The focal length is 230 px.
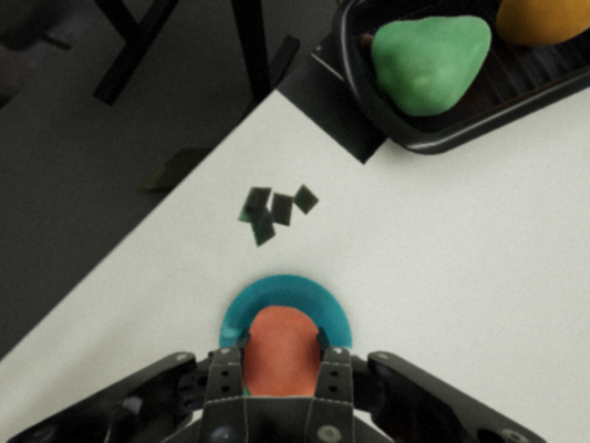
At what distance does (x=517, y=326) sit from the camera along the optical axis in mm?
182

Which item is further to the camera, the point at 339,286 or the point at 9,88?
the point at 9,88

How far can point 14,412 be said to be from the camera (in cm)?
16.6

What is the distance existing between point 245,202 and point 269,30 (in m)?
1.289

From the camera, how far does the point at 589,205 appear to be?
19.7 centimetres

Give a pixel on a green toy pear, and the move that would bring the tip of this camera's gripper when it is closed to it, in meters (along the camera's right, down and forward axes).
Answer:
(414,76), offset (0.086, -0.177, 0.000)

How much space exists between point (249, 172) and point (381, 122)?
112mm

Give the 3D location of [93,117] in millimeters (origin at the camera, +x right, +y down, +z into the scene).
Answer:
(-935, -480, 1016)

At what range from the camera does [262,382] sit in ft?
0.377

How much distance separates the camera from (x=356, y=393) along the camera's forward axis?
0.324ft

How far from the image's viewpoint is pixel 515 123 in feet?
0.679

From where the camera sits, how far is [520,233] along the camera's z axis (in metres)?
0.193

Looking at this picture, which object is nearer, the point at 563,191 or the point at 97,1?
the point at 563,191

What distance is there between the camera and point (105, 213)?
0.954 m

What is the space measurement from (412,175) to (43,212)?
141.4cm

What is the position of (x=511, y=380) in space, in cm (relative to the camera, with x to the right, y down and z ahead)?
(16.5, 12.1, 17.6)

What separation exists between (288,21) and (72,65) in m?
1.064

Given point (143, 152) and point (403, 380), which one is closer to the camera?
point (403, 380)
